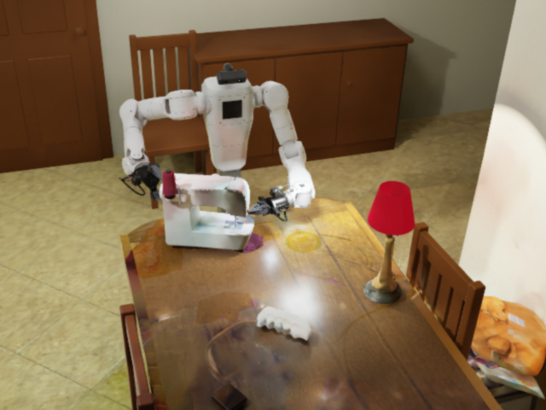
### Checking: how far is the white sewing machine @ <178, 217> from my camera right now (m)? Just the number.
2.82

### Camera distance of the rope wrapped lamp @ <393, 215> (m)? Just the number.
2.44

### Please report the distance between the lens and the small dark rectangular block @ <229, 394>. Measure in m. Just the number.
2.23

### Distance of the white ridged block @ <276, 319> from camera < 4 metres? Write 1 for yes and 0 for no.
1

### Compute the depth of the spot at pixel <175, 220> in camera coordinates. Measure in m. Just the number.
2.83

### Can you tell how far the spot at pixel <44, 318> is from the camera (m)? Just the number.
3.73

